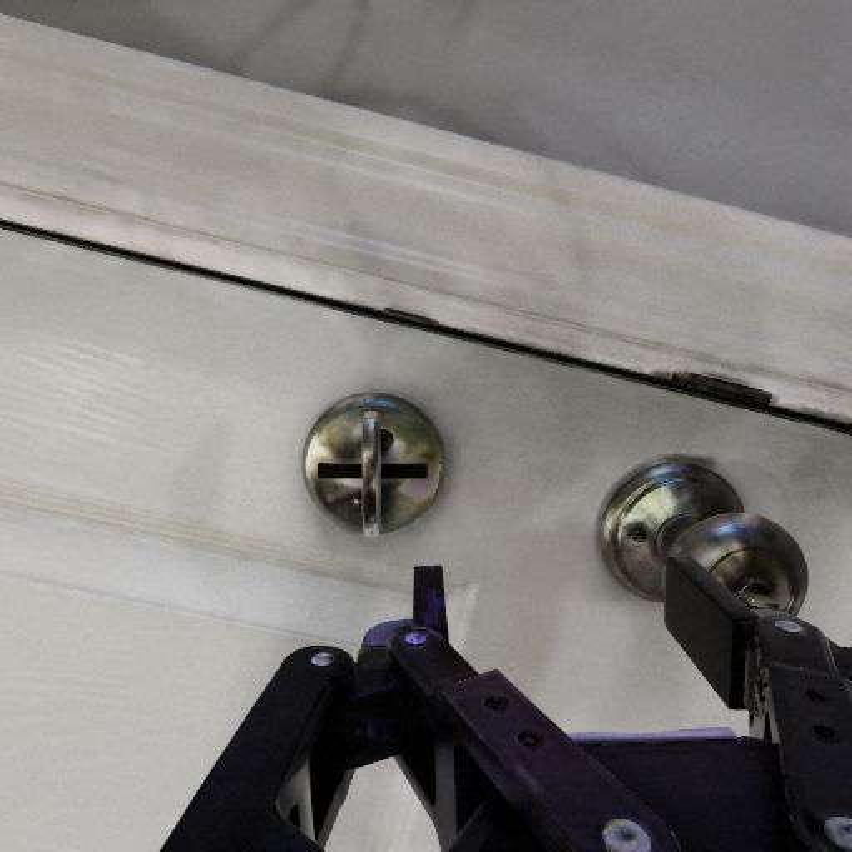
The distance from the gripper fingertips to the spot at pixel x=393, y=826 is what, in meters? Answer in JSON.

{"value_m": 0.203}

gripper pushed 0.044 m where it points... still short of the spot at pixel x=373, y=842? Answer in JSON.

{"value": true}

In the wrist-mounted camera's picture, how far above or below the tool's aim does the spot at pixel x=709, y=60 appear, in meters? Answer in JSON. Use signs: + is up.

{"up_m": 0.181}

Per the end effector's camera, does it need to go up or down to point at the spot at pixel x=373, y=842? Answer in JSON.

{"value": "down"}

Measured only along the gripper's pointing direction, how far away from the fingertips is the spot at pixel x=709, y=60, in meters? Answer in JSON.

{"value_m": 0.081}

